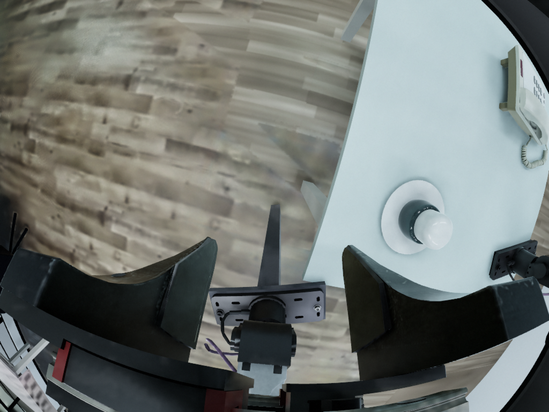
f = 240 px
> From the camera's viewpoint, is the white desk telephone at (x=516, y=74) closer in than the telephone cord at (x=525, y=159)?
yes
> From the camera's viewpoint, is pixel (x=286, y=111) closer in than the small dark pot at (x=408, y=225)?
no
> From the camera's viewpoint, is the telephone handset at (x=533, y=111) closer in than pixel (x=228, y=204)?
yes
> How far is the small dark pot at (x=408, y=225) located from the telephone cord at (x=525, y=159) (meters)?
0.381 m
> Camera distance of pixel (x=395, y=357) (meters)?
0.068 m
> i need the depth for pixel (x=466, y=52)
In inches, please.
12.1 in
